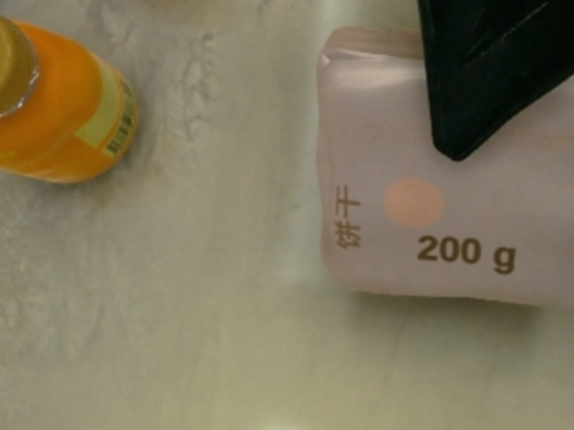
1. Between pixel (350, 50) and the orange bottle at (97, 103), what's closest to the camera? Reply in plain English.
Closer: pixel (350, 50)
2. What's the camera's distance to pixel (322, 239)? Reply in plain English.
About 375 mm from the camera.
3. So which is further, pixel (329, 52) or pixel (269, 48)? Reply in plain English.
Farther: pixel (269, 48)
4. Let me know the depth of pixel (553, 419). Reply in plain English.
The camera is 416 mm from pixel (553, 419).
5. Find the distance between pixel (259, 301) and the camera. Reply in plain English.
Maybe 441 mm.
